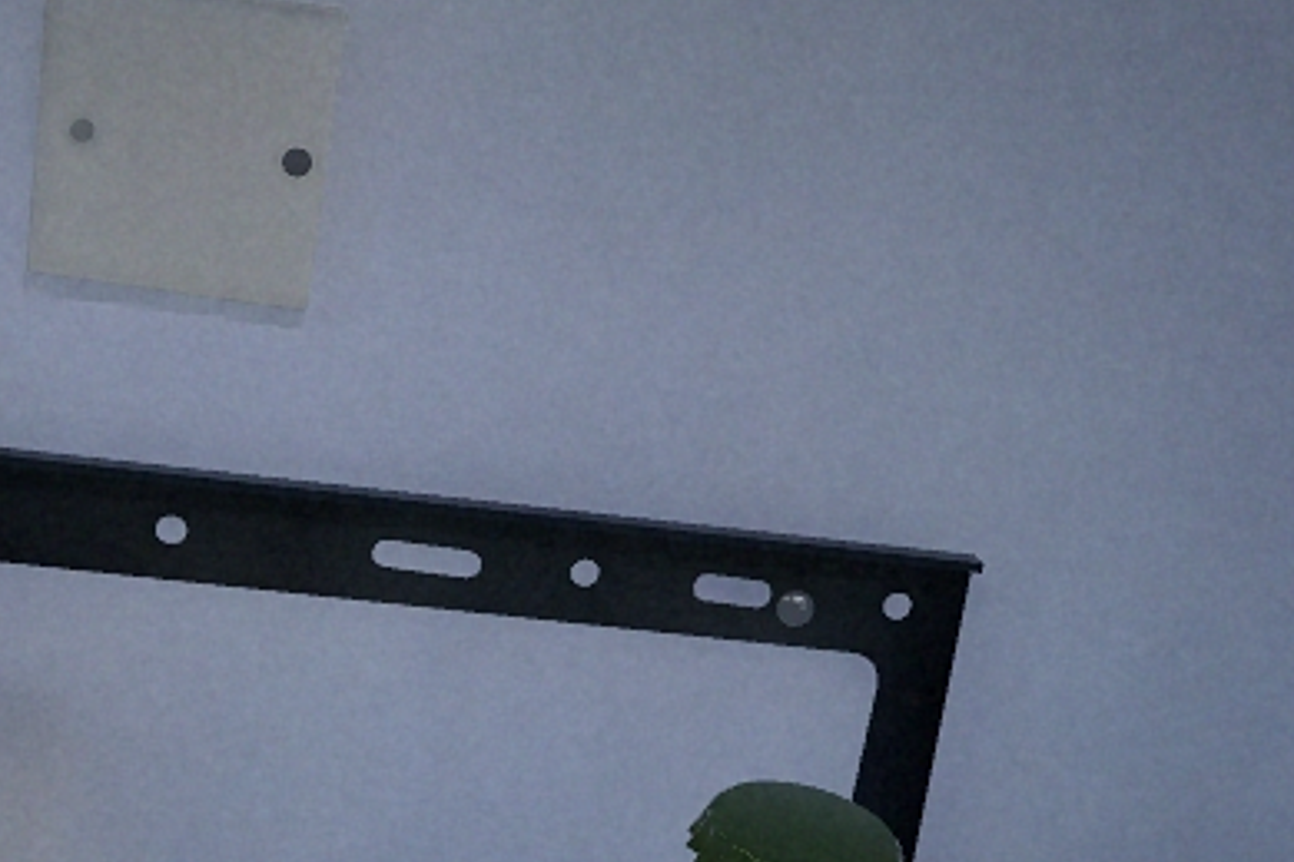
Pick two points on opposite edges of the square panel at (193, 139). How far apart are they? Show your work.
Physical size ≈ 8.1 cm
Edge pixels: (36, 118), (327, 158)
Size in pixels = √((327 − 36)² + (158 − 118)²) = 294 px
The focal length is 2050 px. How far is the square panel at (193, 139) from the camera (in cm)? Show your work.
Depth = focal length × physical size / size in pixels = 2050 × 8.1 / 294 = 56.5 cm
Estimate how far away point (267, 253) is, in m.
0.578
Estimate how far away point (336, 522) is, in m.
0.603
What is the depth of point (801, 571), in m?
0.609
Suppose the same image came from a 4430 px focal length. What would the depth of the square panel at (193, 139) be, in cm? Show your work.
Depth = focal length × physical size / size in pixels = 4430 × 8.1 / 294 = 122.1 cm
